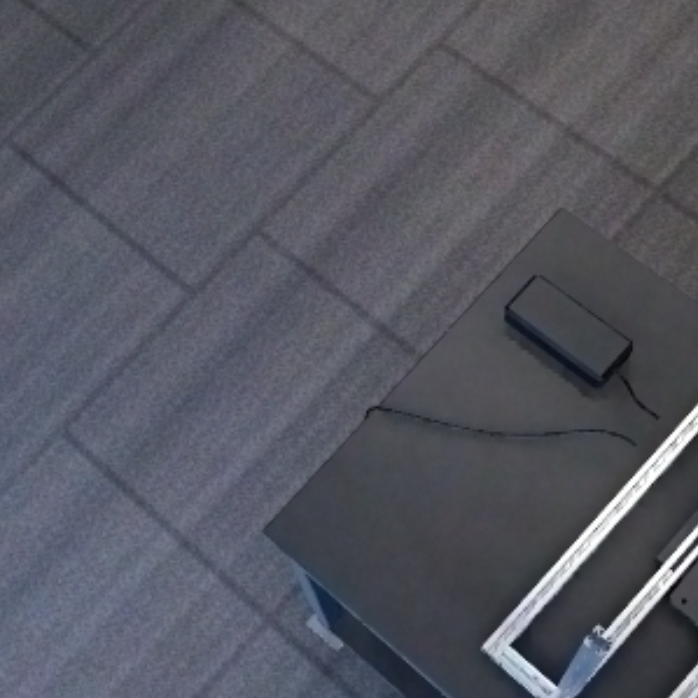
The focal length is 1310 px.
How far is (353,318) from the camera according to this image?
89.99 inches

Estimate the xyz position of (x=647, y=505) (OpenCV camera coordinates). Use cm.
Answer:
(32.5, 17.2, 144.9)

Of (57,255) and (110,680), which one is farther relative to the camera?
(57,255)

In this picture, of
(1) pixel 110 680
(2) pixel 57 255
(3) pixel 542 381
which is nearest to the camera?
(3) pixel 542 381

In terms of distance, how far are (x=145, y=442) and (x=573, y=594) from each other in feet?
3.297

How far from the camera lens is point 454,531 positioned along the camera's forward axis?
4.763 feet

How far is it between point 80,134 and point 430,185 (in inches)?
26.29

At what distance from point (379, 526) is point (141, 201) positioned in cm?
113.3

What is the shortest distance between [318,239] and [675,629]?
3.755ft

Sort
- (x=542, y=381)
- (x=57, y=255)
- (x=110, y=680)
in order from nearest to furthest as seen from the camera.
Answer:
(x=542, y=381), (x=110, y=680), (x=57, y=255)

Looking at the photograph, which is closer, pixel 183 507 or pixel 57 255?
pixel 183 507

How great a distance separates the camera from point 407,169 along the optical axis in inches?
94.11

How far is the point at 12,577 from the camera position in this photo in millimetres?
2148

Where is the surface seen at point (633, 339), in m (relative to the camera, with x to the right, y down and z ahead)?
(0.324, -0.010, 1.524)

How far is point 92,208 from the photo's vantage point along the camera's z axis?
2.406m

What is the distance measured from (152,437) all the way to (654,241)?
0.925 m

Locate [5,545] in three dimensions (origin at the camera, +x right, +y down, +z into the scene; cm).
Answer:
(-58.1, 33.1, 217.0)

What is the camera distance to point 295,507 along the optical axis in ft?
4.836

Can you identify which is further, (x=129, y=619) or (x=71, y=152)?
(x=71, y=152)

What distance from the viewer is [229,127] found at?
245.1 cm

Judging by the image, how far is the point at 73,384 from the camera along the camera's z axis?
2.275 metres

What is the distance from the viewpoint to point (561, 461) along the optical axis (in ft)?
4.838

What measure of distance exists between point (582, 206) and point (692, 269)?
0.711 feet
